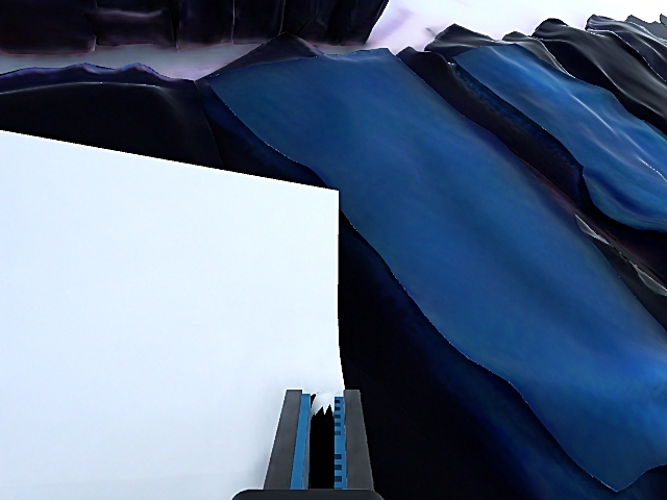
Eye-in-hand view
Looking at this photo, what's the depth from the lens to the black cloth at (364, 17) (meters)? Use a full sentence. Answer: The black cloth at (364, 17) lies at roughly 0.470 m from the camera.
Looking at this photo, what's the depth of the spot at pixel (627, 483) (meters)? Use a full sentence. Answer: The spot at pixel (627, 483) lies at roughly 0.221 m from the camera.
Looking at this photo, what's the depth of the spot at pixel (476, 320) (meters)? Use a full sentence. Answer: The spot at pixel (476, 320) lies at roughly 0.260 m from the camera.
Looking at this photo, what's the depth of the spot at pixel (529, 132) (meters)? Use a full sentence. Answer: The spot at pixel (529, 132) lies at roughly 0.492 m from the camera.
